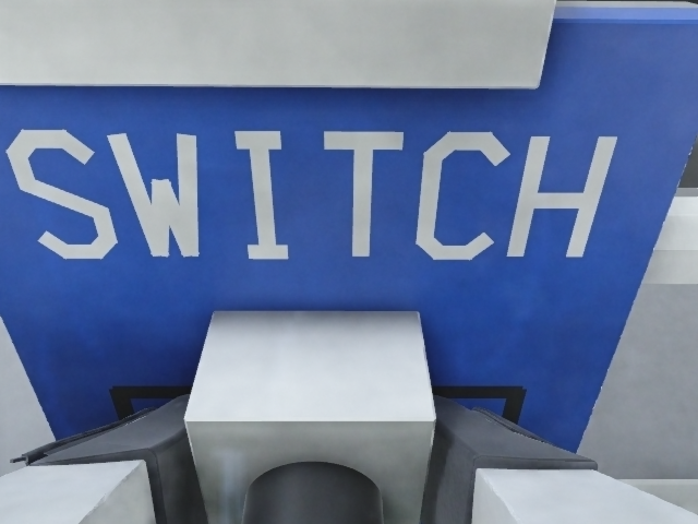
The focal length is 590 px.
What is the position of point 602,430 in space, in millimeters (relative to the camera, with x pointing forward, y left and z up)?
(148, -64, -42)

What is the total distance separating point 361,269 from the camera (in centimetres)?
7.0

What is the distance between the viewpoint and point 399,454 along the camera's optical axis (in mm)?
64

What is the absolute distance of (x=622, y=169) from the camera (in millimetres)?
63

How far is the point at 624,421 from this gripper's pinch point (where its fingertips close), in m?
0.10

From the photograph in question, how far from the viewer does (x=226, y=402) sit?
0.06 metres

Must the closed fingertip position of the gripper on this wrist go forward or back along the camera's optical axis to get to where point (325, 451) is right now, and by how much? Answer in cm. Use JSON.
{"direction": "back", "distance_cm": 2.5}

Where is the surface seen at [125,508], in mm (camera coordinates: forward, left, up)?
(54, 20, -23)

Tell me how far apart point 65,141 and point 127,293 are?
0.02m

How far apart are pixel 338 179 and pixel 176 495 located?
0.128ft

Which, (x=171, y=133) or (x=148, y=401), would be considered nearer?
(x=171, y=133)

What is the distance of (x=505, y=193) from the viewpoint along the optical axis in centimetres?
6.4

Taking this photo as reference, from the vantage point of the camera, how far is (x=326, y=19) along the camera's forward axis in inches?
1.95

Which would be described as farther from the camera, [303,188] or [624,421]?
[624,421]

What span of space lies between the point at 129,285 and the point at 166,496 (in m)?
0.03

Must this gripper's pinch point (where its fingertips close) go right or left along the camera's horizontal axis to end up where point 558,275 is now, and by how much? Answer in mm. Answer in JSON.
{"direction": "right", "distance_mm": 30}

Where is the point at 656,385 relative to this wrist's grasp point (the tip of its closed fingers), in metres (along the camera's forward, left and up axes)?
(0.066, -0.085, -0.004)

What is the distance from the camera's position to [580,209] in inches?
2.59

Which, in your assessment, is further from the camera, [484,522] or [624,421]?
[624,421]

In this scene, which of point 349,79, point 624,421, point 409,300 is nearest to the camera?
point 349,79

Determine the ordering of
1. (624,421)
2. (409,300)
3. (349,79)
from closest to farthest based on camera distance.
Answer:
(349,79) → (409,300) → (624,421)

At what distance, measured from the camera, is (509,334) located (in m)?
0.08

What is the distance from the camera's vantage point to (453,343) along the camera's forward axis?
3.05 inches

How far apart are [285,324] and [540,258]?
32 mm

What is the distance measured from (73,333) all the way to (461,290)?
50mm

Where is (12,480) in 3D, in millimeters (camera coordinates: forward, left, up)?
(53, 30, -20)

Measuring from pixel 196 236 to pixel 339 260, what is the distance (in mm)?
17
